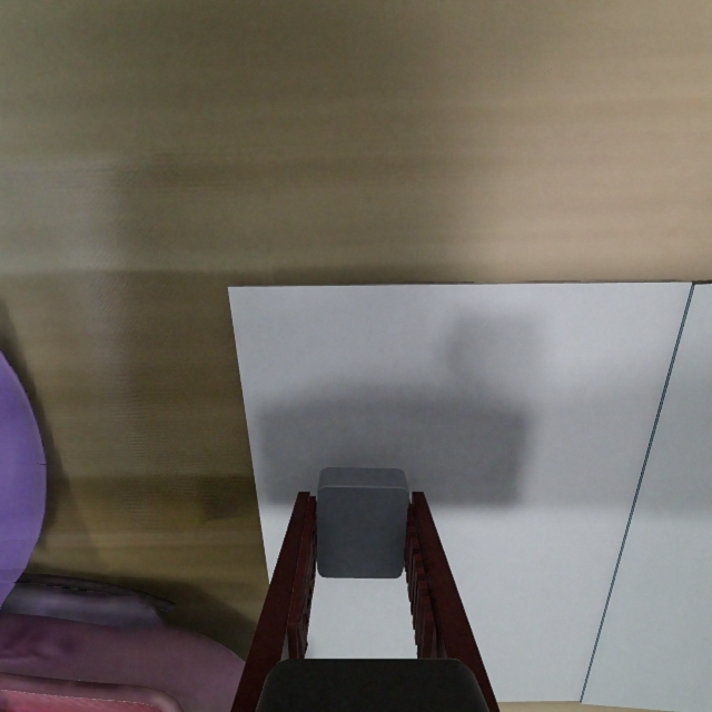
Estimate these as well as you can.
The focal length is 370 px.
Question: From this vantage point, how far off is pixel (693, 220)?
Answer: 116 mm

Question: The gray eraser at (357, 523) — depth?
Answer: 114 mm

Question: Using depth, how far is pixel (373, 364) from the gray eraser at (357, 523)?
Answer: 51 mm

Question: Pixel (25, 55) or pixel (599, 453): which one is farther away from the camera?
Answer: pixel (599, 453)

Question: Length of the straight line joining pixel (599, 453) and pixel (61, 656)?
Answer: 214 mm

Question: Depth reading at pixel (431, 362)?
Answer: 128 mm

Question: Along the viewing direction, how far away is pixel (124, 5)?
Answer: 99 mm

